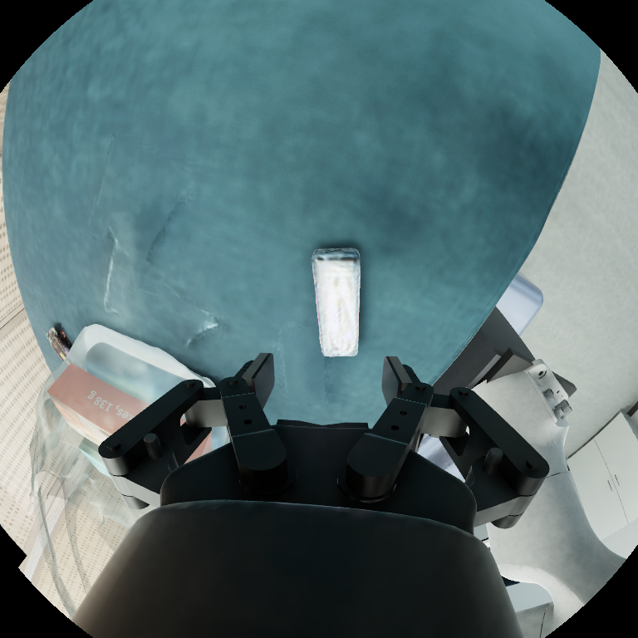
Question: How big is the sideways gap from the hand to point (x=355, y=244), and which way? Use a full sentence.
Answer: The side-to-side move that centers the gripper on point (x=355, y=244) is 0.020m to the right.

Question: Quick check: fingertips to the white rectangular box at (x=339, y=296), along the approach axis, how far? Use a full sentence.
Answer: Looking down the gripper's axis, the fingertips are behind the white rectangular box by 0.077m.

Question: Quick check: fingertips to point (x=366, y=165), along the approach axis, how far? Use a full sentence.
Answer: Counting only the direction the gripper points, point (x=366, y=165) is ahead of the jaw tips by 0.060m.

